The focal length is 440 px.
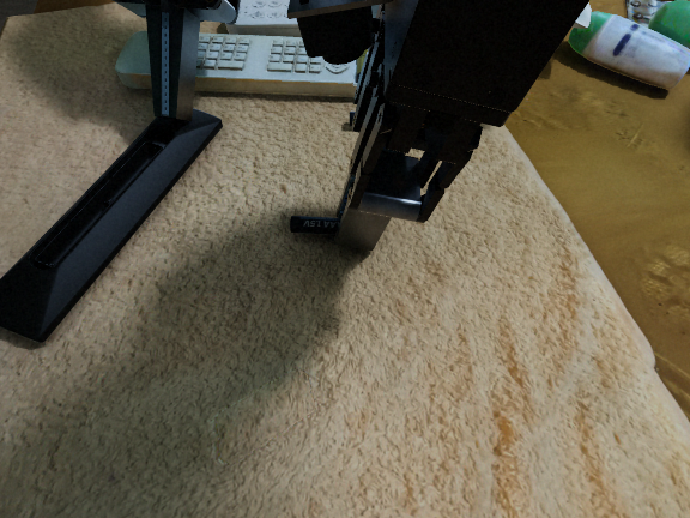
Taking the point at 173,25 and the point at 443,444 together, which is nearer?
the point at 443,444

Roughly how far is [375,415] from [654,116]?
1.040ft

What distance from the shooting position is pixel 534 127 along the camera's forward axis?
33.0cm

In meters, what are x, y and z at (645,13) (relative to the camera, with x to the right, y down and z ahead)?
(0.283, -0.231, 0.414)

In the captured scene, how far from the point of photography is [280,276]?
0.254 metres

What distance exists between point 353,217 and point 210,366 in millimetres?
105

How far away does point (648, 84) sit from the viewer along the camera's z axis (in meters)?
0.360

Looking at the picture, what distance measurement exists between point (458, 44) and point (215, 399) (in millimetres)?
185

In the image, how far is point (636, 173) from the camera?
0.306 m

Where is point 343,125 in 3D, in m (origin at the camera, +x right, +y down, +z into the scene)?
(-0.001, -0.097, 0.323)

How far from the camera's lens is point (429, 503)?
194 millimetres

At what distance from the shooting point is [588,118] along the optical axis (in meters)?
0.337

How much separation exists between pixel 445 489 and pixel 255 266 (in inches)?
5.91

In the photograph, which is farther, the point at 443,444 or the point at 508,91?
the point at 443,444

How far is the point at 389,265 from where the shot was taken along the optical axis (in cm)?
25.9

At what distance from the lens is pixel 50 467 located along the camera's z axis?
0.657 ft

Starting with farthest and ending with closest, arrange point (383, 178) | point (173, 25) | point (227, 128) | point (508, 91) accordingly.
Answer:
point (227, 128) > point (173, 25) > point (383, 178) > point (508, 91)

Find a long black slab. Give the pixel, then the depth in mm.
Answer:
(163, 142), 295 mm
